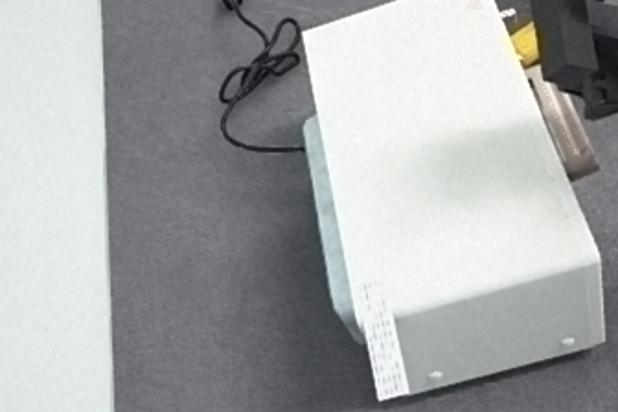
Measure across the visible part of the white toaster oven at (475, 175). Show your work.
Physical size ≈ 26.2 cm
Opposite edges: (316, 218), (592, 145)
Size in pixels = sqrt((592 - 316)^2 + (218 - 145)^2) = 285 px
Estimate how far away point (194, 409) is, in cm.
88.2
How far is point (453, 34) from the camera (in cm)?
80.9
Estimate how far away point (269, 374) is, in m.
0.88
